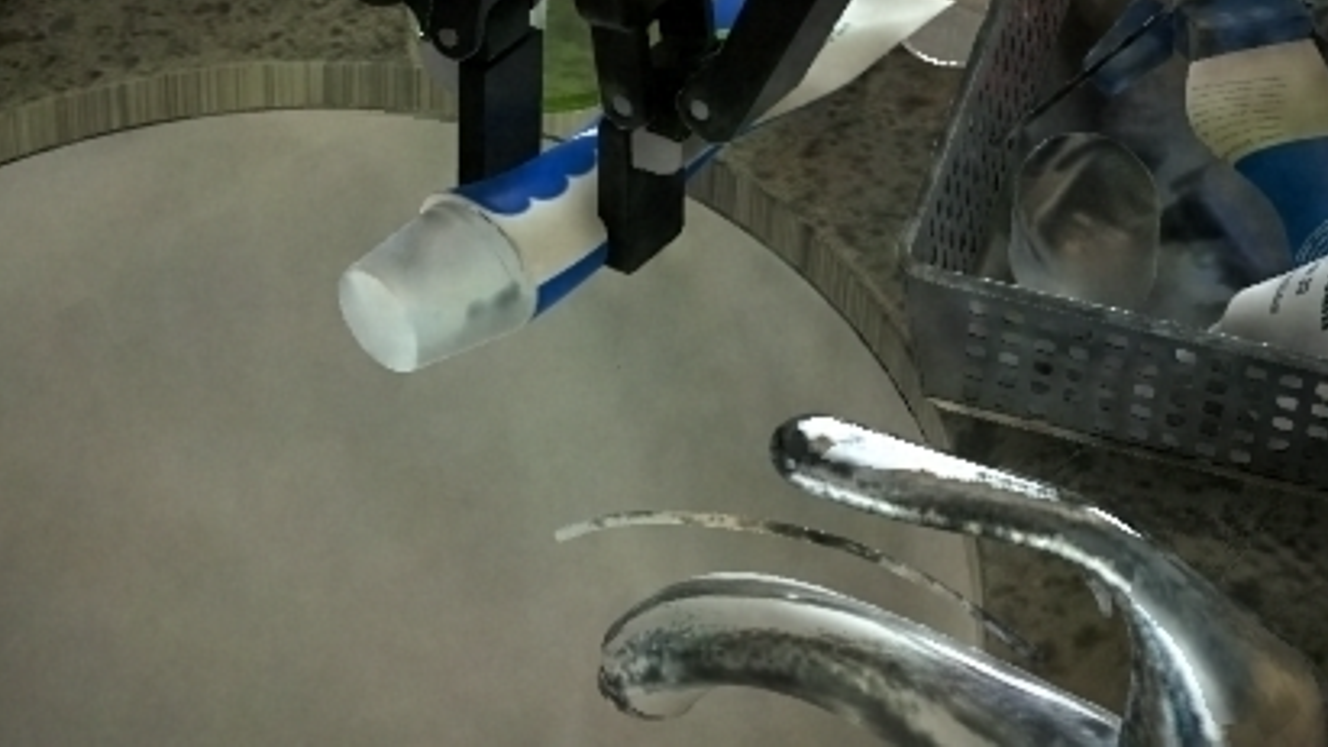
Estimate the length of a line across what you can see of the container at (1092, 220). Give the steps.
Actual size ≈ 3.6 cm
Edges: (1011, 213), (1159, 227)
Size in the image = √((1159 - 1011)² + (227 - 213)²) = 149 px
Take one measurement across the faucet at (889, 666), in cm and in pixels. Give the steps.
Actual size ≈ 9.2 cm
Edges: (604, 636), (1049, 683)
Size in the image = √((1049 - 604)² + (683 - 636)²) = 447 px
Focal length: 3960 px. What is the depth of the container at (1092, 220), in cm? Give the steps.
Depth = focal length × actual size / size in the image = 3960 × 3.6 / 149 = 95.7 cm
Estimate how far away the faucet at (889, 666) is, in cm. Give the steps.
Depth = focal length × actual size / size in the image = 3960 × 9.2 / 447 = 81.5 cm
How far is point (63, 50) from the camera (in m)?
1.039
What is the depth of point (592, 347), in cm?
105.5
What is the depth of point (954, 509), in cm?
76.3
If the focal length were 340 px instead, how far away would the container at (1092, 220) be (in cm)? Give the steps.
Depth = focal length × actual size / size in the image = 340 × 3.6 / 149 = 8.2 cm
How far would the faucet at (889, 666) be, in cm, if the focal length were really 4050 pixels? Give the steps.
Depth = focal length × actual size / size in the image = 4050 × 9.2 / 447 = 83.4 cm
